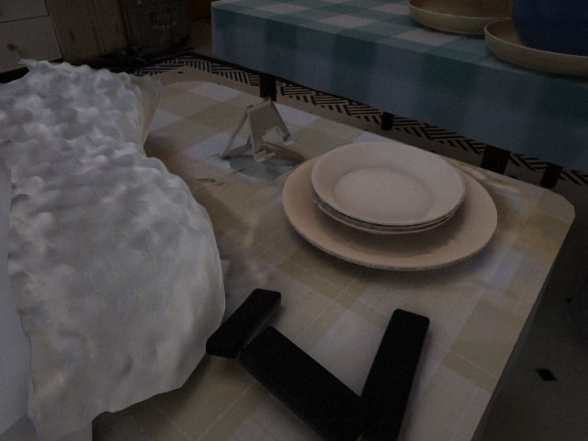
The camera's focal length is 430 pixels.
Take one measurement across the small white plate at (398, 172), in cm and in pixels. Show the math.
True size: about 13.9 cm
Opposite edges: (312, 183), (462, 183)
Size in pixels = 462 - 312 = 150 px
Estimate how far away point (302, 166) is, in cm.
44.5
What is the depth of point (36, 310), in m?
0.211
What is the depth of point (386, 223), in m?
0.350
